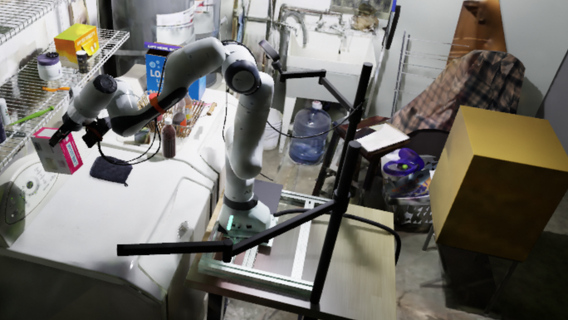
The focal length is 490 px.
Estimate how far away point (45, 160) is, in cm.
170.9
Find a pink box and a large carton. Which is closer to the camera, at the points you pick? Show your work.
Pink box: pixel (67, 162), depth: about 167.3 cm
Large carton: pixel (513, 169), depth: about 220.1 cm
Depths: 167.3 < 220.1
Answer: pink box
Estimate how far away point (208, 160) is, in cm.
225.6
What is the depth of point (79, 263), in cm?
166.6
